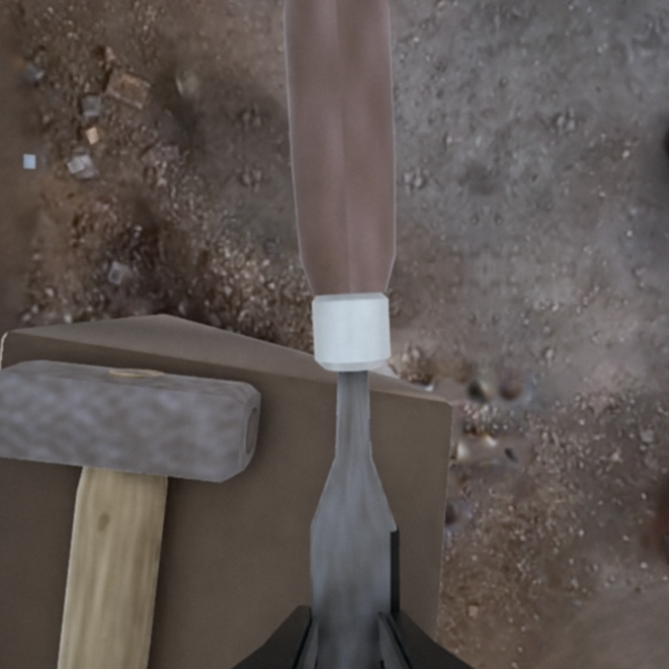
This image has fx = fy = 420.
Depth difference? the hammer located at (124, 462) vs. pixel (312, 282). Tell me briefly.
The depth of the hammer located at (124, 462) exceeds that of pixel (312, 282) by 5 cm.
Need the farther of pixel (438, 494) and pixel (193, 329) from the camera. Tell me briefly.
Of pixel (438, 494) and pixel (193, 329), the more remote from the camera is pixel (193, 329).
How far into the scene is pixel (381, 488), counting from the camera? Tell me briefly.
The distance from the camera to pixel (381, 488) is 11 cm.
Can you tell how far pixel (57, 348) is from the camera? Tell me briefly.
From the lens, pixel (57, 348) is about 20 cm away.
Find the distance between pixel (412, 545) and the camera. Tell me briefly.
The estimated depth of pixel (412, 545) from the camera is 18 cm.
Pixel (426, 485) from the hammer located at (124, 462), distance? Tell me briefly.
distance from pixel (426, 485) to the hammer located at (124, 462) is roughly 12 cm
